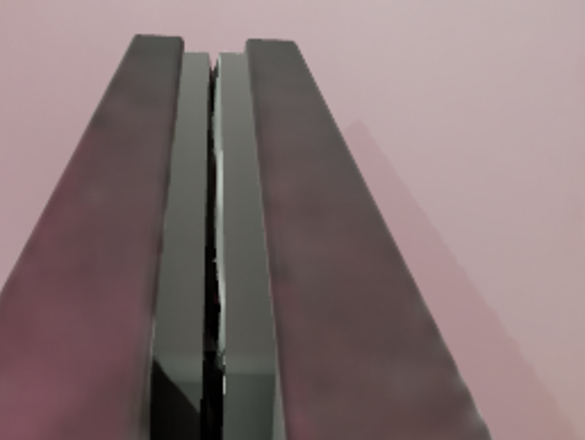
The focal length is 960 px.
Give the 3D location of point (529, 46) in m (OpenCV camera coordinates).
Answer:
(0.017, -0.013, 0.072)

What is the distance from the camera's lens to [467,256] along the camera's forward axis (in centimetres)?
8.5

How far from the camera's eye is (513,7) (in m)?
0.071

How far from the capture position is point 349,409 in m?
0.033

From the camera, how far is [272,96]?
63mm

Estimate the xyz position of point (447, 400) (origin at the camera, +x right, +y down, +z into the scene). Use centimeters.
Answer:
(0.5, 0.6, 3.4)

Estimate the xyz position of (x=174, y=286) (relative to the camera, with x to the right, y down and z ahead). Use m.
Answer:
(-0.005, 0.003, 0.041)

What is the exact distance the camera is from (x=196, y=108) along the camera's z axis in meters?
0.062

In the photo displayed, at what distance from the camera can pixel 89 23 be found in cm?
11.2

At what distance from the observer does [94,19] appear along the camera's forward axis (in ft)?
0.364

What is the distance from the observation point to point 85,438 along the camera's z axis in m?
0.030

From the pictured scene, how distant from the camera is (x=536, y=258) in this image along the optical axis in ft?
0.261

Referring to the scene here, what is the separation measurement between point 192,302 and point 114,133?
1.8cm
